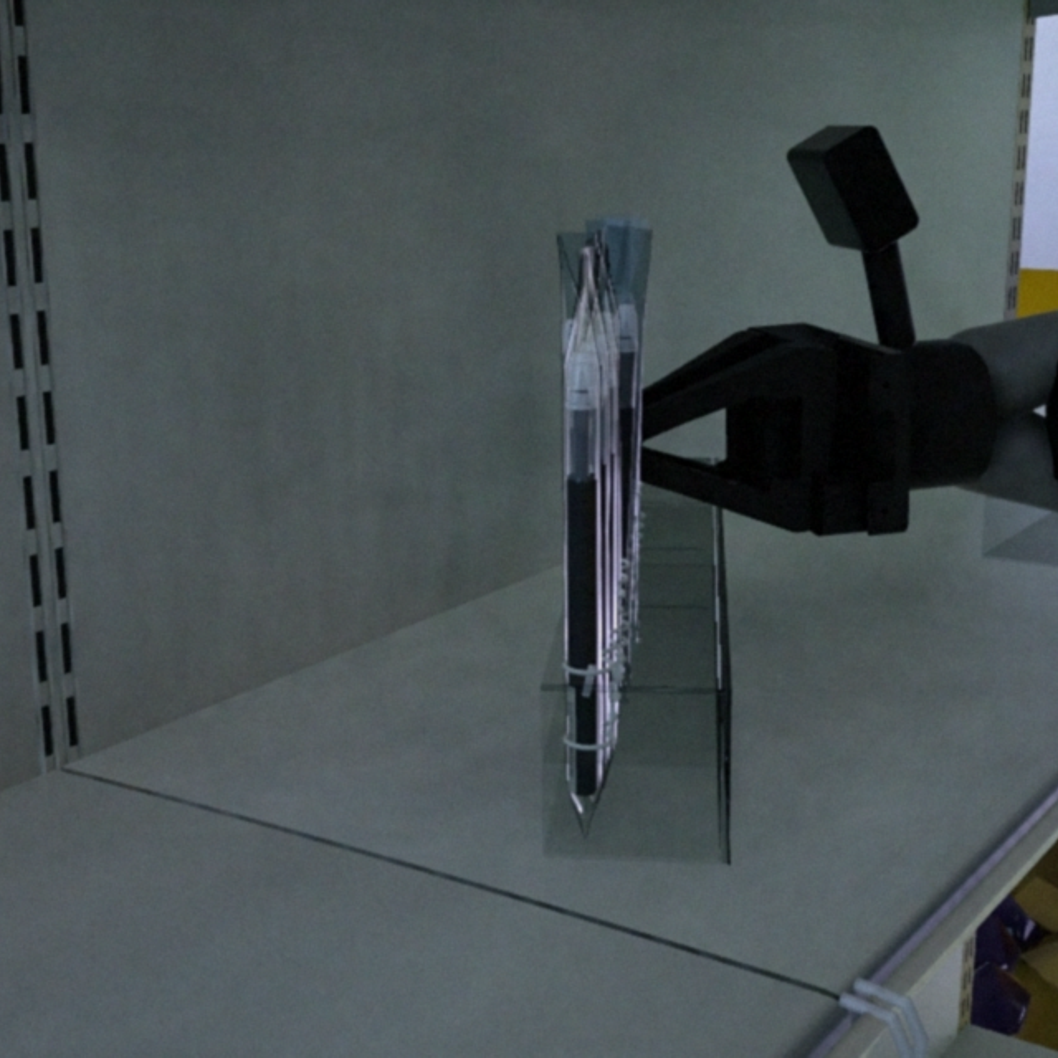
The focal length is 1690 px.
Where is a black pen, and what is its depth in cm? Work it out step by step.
Location: (584, 386)
Edge pixels: (580, 271), (584, 670)
Size in pixels = sqrt((584 - 580)^2 + (670 - 271)^2) = 399 px
Physical size ≈ 10.7 cm
Depth = focal length * physical size / size in pixels = 1690 * 10.7 / 399 = 45.3 cm
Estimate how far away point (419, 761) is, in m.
0.532
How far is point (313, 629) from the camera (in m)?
0.635
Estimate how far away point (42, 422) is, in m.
0.516
